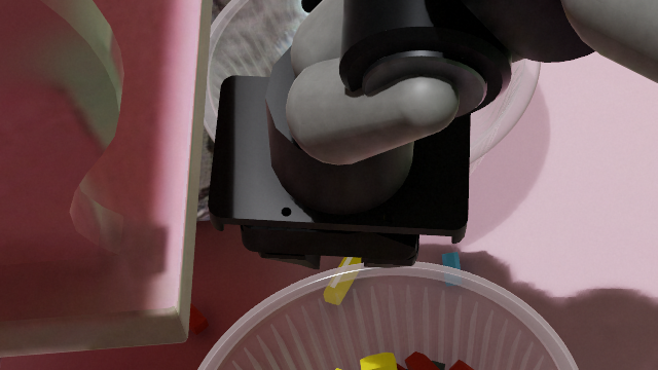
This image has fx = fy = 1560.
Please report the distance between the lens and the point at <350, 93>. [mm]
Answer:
535 mm.
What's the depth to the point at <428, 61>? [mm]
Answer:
506 mm.
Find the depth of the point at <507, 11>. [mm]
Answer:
474 mm.
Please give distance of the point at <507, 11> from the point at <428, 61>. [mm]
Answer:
41 mm.
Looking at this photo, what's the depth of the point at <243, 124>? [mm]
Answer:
629 mm.
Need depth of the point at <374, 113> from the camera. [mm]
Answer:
524 mm.
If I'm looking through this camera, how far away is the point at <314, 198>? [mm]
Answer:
603 mm.
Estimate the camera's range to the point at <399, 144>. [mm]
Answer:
536 mm.
